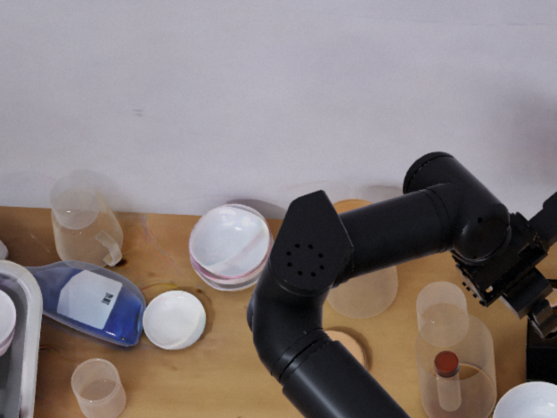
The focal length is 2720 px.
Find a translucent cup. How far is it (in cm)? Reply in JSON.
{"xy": [103, 382], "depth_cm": 366.1}
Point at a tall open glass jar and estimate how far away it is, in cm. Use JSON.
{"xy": [439, 332], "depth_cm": 350.3}
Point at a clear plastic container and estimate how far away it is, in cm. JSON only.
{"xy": [82, 246], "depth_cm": 368.8}
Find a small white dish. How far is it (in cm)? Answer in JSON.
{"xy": [164, 313], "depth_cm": 368.5}
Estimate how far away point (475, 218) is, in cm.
307.1
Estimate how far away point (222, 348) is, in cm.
365.6
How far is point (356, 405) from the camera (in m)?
2.912
